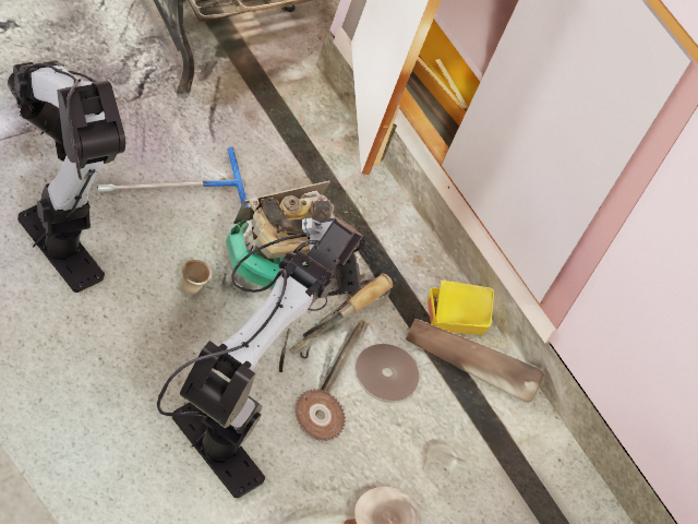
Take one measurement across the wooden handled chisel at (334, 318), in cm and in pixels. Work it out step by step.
True size ≈ 24.6 cm
Opposite edges: (290, 352), (390, 277)
Size in the image = √((390 − 290)² + (352 − 277)²) = 125 px
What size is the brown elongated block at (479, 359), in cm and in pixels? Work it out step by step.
True size ≈ 26.8 cm
Opposite edges: (410, 327), (538, 388)
Size in the image = √((538 − 410)² + (388 − 327)²) = 142 px
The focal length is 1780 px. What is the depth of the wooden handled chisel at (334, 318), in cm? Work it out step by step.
Depth = focal length × true size ÷ size in the image = 1780 × 24.6 ÷ 125 = 350.3 cm
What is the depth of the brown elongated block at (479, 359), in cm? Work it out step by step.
Depth = focal length × true size ÷ size in the image = 1780 × 26.8 ÷ 142 = 335.9 cm
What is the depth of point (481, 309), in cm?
344.6
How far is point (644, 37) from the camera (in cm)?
287.0
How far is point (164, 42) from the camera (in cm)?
371.3
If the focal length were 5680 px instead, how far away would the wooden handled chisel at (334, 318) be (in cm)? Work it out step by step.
Depth = focal length × true size ÷ size in the image = 5680 × 24.6 ÷ 125 = 1117.8 cm
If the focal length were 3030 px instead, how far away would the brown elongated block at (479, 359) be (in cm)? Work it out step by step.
Depth = focal length × true size ÷ size in the image = 3030 × 26.8 ÷ 142 = 571.9 cm
